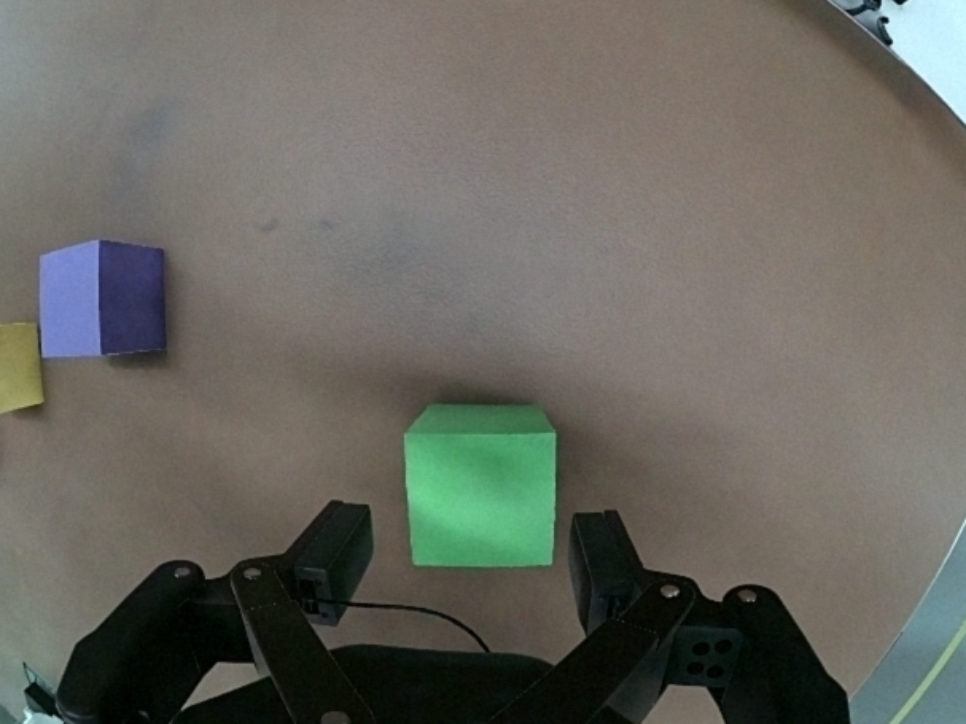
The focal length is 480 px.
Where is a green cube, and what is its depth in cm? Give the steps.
Pixel: (460, 463)
Opposite edges: (406, 485), (555, 485)
Span in pixels = 555 − 406 = 149 px
Physical span ≈ 6.0 cm
Distance from the camera = focal length × physical span / span in pixels = 480 × 6.0 / 149 = 19.3 cm
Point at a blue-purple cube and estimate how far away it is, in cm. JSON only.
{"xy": [77, 293], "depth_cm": 18.4}
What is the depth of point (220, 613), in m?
0.089
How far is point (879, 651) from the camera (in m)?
0.260
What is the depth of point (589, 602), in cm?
11.0
